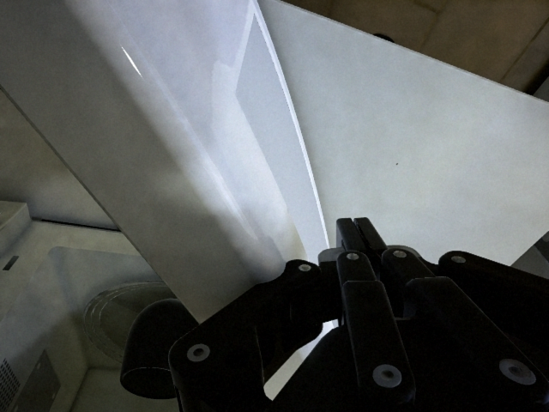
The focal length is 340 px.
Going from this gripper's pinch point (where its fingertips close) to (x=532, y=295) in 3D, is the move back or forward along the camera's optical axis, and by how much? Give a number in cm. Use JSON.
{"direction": "back", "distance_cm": 7.1}

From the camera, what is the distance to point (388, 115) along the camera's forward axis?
1.308 ft

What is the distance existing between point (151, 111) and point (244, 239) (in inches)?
1.74

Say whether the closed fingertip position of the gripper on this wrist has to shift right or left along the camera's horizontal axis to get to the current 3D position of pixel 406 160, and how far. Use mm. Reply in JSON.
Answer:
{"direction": "right", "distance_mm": 130}

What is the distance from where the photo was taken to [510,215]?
1.627 feet

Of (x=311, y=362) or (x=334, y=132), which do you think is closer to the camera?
(x=311, y=362)

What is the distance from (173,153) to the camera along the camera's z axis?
8.2cm

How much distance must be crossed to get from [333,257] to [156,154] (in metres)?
0.081

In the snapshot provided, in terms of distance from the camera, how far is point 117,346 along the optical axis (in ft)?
1.943

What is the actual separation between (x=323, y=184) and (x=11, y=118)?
0.387m

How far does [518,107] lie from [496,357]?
0.423 m

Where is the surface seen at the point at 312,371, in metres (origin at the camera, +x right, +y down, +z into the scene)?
(0.009, 0.039, 0.080)

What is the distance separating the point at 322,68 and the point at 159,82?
323mm

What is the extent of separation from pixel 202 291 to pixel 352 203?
1.278ft

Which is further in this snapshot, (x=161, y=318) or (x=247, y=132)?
(x=161, y=318)

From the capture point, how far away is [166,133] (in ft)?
0.260

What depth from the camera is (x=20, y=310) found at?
1.309 feet

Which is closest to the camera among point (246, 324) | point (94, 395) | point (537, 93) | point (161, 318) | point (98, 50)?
point (98, 50)

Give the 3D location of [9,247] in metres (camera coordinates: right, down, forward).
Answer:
(-0.339, 0.053, 0.436)

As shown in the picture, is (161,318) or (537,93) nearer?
(161,318)

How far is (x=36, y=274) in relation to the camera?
1.386 feet

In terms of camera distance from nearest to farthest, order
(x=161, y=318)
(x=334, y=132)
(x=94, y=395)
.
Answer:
(x=334, y=132)
(x=161, y=318)
(x=94, y=395)

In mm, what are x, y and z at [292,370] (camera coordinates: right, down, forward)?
(8, 72, 149)

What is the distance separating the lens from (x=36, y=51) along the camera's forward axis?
7.0 centimetres

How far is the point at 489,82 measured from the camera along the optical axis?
37.5 centimetres

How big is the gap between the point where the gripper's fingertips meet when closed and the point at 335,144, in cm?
27.1

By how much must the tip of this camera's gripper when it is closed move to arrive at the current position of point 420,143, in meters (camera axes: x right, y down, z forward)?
(0.143, -0.092, 0.252)
